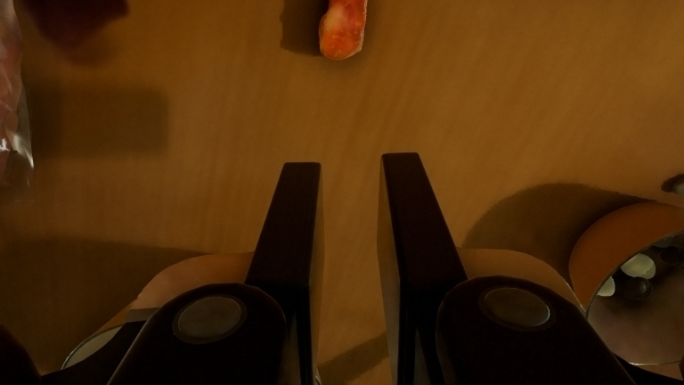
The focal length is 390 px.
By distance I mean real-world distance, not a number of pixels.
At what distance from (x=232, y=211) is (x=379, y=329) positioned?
0.082 meters

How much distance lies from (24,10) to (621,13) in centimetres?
16.7

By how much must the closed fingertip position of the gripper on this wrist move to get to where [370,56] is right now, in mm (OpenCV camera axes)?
(6, -44, 38)

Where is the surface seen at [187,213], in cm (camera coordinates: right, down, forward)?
(-5.5, 0.7, 14.0)

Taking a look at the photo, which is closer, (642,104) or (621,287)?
(642,104)

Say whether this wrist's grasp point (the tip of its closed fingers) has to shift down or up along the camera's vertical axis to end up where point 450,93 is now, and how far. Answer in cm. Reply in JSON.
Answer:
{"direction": "up", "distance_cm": 3.5}

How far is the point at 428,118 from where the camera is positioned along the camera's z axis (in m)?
0.125

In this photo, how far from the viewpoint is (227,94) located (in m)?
0.120

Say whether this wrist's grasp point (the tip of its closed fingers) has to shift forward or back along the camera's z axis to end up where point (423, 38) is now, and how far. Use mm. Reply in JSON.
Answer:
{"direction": "forward", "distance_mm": 36}

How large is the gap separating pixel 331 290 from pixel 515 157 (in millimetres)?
85

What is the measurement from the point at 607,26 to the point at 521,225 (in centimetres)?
6.9

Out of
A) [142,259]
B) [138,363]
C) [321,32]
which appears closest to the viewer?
[138,363]

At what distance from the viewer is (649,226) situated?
12.2 centimetres

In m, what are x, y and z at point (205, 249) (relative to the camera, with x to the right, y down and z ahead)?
(-0.052, 0.022, 0.147)

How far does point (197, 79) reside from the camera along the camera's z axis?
11.7 cm

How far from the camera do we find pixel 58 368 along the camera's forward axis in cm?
17.7

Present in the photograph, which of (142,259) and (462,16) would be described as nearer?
(462,16)

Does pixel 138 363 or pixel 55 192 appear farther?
pixel 55 192

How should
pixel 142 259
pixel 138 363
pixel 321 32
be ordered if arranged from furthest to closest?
pixel 142 259
pixel 321 32
pixel 138 363

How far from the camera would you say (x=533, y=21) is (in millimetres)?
112

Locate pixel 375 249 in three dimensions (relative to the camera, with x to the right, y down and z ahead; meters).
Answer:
(0.013, 0.022, 0.149)

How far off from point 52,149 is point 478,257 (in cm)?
13.8

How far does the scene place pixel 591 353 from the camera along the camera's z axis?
2.7 cm

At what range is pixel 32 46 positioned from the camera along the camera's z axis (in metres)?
0.112

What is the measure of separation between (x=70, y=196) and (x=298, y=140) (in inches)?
3.24

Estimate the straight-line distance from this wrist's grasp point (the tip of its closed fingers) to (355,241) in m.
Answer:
0.072

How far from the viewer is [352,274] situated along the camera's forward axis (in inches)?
6.08
